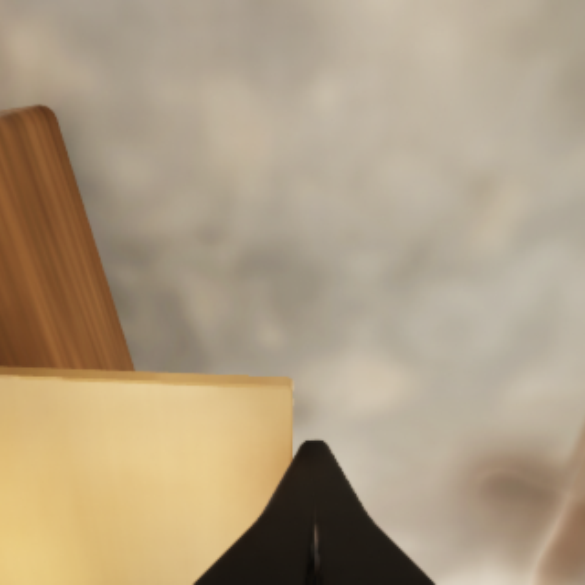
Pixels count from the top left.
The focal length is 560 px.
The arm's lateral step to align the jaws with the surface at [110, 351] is 6 cm left.
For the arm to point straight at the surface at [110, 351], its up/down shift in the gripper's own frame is 1 cm down.
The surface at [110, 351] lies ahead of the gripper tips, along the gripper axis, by 6 cm.
